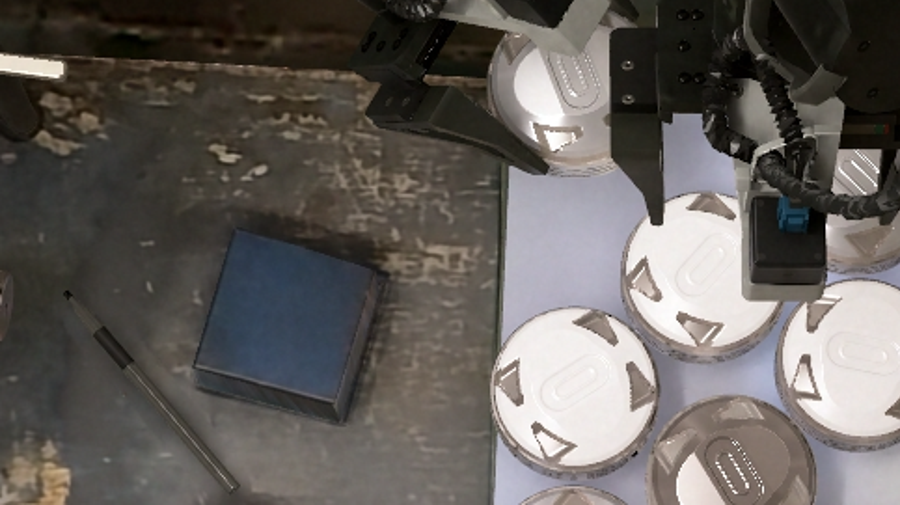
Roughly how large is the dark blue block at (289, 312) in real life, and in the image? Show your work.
Actual size ≈ 7.8 cm
Edges: (263, 402), (309, 249)
Apparent size = √((309 - 263)² + (402 - 249)²) = 160 px
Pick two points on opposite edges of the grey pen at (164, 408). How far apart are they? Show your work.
Actual size ≈ 13.3 cm
Edges: (65, 291), (235, 491)
Apparent size = √((235 - 65)² + (491 - 291)²) = 262 px
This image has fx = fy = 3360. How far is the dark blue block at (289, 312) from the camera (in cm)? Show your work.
Distance from the camera = focal length · actual size / apparent size = 3360 · 7.8 / 160 = 163.8 cm
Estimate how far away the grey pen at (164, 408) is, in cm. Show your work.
Distance from the camera = focal length · actual size / apparent size = 3360 · 13.3 / 262 = 170.6 cm
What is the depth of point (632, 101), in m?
1.388
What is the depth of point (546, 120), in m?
1.571
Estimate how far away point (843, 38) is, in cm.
124.6
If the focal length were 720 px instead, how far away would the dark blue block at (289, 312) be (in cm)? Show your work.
Distance from the camera = focal length · actual size / apparent size = 720 · 7.8 / 160 = 35.1 cm
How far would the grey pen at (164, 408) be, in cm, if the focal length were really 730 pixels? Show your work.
Distance from the camera = focal length · actual size / apparent size = 730 · 13.3 / 262 = 37.1 cm
